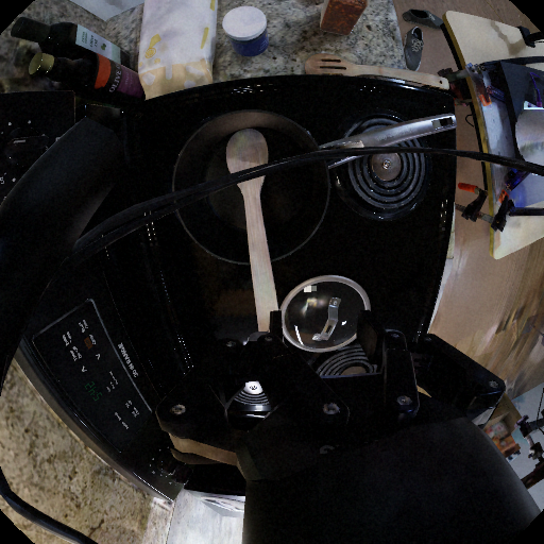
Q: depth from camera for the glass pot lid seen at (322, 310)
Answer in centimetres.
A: 44.0 cm.
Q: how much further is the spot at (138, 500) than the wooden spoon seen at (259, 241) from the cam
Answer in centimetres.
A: 4.5 cm.
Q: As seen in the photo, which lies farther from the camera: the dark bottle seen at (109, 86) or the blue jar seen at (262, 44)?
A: The blue jar.
